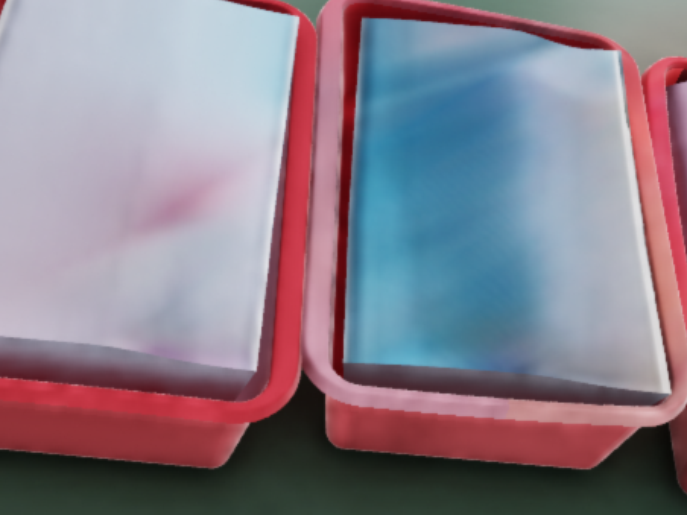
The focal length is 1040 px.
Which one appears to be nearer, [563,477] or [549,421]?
[549,421]

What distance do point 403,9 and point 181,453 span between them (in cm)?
23.5

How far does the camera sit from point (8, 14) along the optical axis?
0.442m

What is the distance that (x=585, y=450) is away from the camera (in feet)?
1.392

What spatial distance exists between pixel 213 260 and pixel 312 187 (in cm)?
6.1

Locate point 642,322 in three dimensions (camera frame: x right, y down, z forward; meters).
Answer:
(0.117, 0.026, 0.405)

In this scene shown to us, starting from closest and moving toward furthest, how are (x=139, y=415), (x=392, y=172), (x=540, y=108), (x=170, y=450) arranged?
(x=139, y=415)
(x=170, y=450)
(x=392, y=172)
(x=540, y=108)

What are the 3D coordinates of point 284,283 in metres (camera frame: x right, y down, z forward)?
(-0.022, 0.010, 0.397)

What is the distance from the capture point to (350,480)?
0.429 meters

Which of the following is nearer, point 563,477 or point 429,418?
point 429,418

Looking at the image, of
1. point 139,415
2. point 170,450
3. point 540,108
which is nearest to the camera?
point 139,415

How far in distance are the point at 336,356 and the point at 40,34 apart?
185 millimetres

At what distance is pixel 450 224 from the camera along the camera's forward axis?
41.7 cm

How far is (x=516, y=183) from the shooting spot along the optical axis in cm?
43.2

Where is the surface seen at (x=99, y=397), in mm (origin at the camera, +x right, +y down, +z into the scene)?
(-84, 48, 360)

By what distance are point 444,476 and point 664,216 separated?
148mm

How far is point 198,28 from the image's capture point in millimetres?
447

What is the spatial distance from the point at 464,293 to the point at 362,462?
0.291 feet

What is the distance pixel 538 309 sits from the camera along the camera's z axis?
0.398 metres

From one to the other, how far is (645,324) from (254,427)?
0.164 meters

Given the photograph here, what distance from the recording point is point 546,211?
42.7cm

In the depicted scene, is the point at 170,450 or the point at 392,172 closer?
the point at 170,450

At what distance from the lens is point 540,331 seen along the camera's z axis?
392mm
